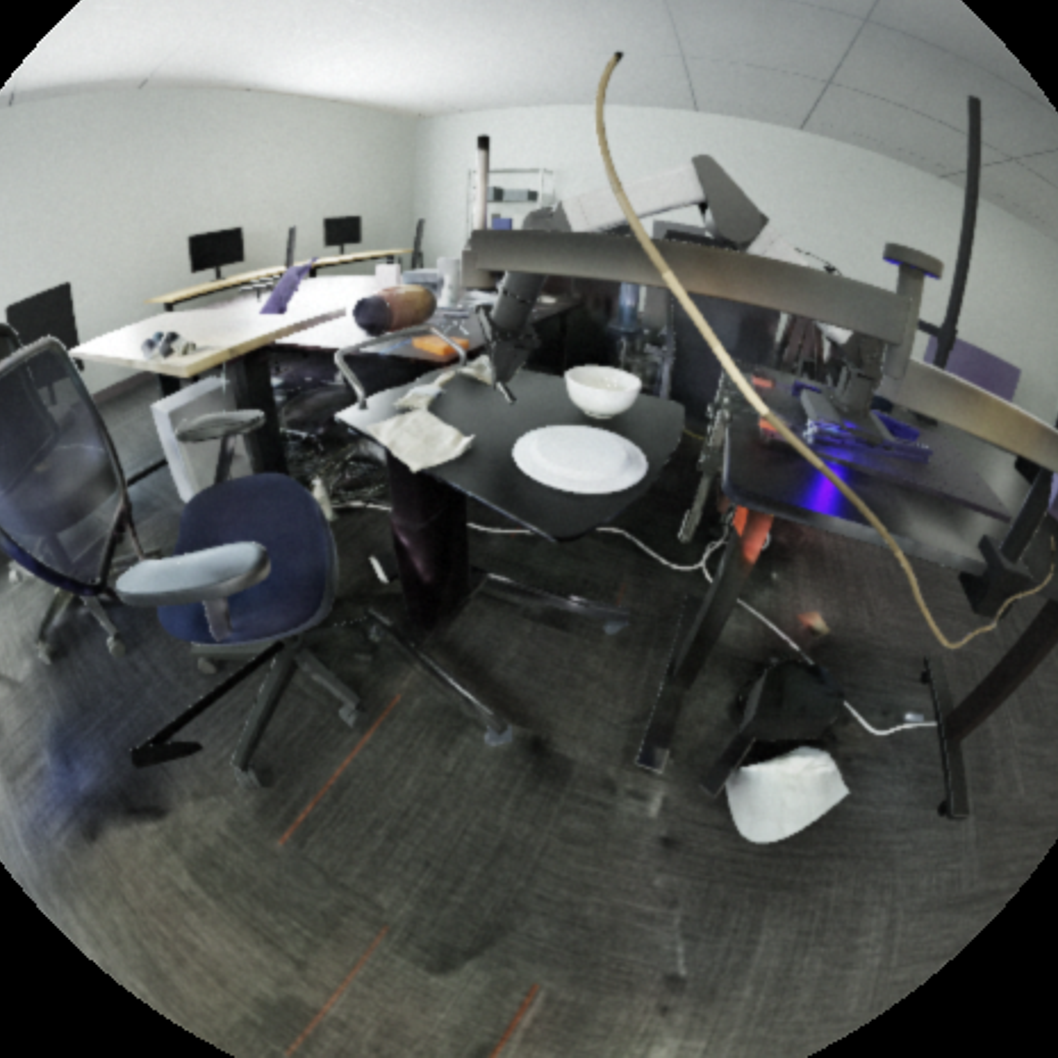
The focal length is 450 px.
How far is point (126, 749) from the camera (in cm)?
67.0
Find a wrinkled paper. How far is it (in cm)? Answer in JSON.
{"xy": [417, 437], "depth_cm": 64.7}
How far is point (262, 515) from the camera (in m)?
0.789
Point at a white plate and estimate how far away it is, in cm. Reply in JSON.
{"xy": [551, 465], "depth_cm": 58.6}
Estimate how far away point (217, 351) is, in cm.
93.6
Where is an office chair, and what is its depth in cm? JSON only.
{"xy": [249, 599], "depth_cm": 59.5}
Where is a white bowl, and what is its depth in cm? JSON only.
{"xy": [594, 394], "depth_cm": 69.6}
